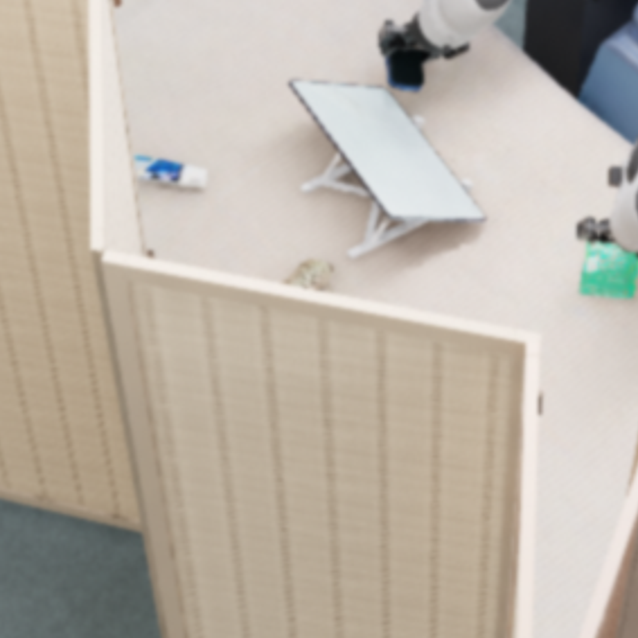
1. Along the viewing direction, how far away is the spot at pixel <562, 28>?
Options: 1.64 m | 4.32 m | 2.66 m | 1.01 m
4.32 m
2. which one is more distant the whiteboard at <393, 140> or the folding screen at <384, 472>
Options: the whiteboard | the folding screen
the whiteboard
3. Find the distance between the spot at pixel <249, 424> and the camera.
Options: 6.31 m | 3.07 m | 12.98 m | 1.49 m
3.07 m
